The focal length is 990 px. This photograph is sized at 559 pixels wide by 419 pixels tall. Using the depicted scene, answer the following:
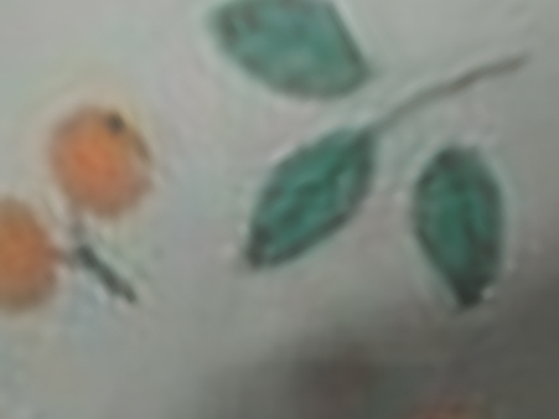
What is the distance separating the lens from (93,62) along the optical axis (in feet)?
0.722

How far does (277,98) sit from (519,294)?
67 mm

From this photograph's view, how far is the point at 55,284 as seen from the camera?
219mm

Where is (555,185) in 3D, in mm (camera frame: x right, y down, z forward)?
(60, -5, 213)

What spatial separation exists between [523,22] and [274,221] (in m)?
0.068

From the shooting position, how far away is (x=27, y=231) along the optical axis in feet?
0.722

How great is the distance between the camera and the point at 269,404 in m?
0.216

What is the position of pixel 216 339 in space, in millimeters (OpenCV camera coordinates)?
(-14, 28, 217)

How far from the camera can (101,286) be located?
0.219 m

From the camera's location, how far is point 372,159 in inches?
8.48

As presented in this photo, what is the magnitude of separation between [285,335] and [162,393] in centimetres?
3.0

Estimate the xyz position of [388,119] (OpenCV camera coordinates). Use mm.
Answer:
(23, -19, 215)

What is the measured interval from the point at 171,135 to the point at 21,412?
0.069 meters

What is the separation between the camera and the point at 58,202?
8.66 inches

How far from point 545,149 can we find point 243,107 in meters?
0.066

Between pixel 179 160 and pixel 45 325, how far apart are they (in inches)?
1.83

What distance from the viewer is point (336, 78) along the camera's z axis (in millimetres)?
217

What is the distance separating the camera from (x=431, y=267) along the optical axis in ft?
0.702
